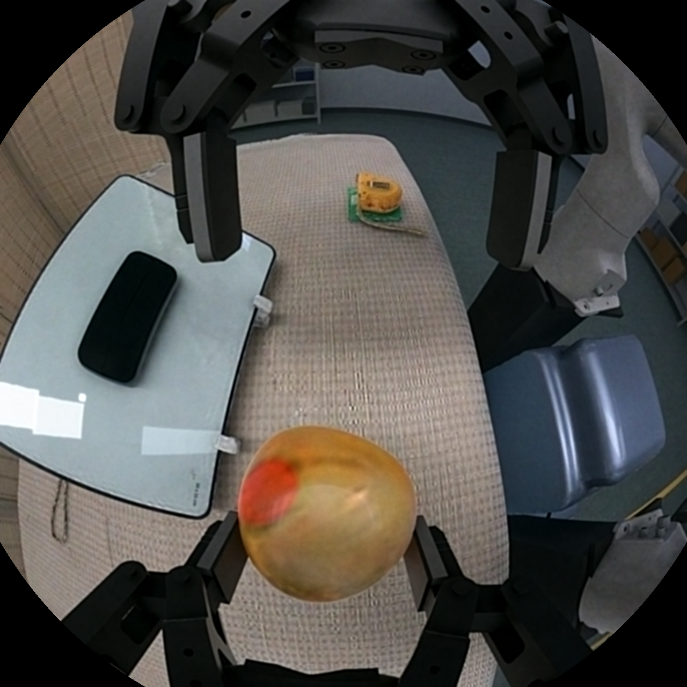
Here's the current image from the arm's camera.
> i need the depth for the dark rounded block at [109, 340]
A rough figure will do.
The dark rounded block at [109, 340] has a depth from the camera of 0.15 meters.
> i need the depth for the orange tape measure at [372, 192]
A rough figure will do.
The orange tape measure at [372, 192] has a depth from the camera of 0.35 meters.
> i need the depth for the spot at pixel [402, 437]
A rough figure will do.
The spot at pixel [402, 437] has a depth from the camera of 0.25 meters.
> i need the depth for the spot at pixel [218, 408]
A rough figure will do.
The spot at pixel [218, 408] has a depth from the camera of 0.22 meters.
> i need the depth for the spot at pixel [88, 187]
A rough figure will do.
The spot at pixel [88, 187] has a depth from the camera of 0.48 meters.
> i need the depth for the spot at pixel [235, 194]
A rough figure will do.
The spot at pixel [235, 194] has a depth from the camera of 0.07 meters.
